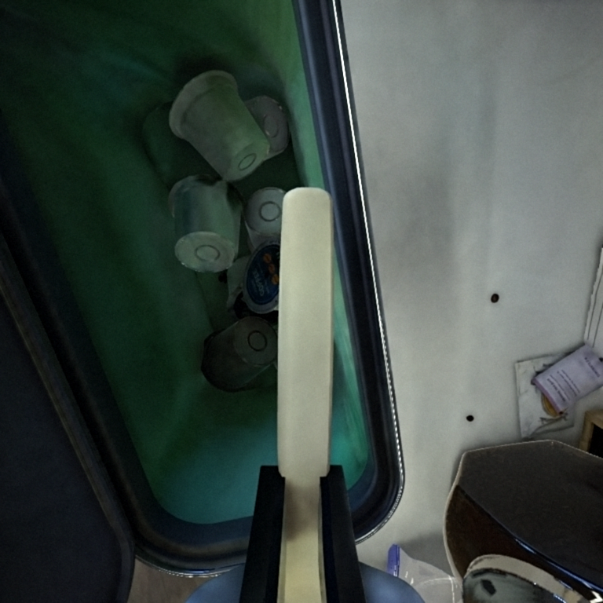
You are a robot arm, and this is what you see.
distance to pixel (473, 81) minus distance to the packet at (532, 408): -9 centimeters
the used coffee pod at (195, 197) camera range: 19 centimeters
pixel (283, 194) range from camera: 21 centimeters
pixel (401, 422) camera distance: 37 centimeters
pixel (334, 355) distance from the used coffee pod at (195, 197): 16 centimeters
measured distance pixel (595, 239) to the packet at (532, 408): 20 centimeters
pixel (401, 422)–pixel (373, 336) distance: 31 centimeters
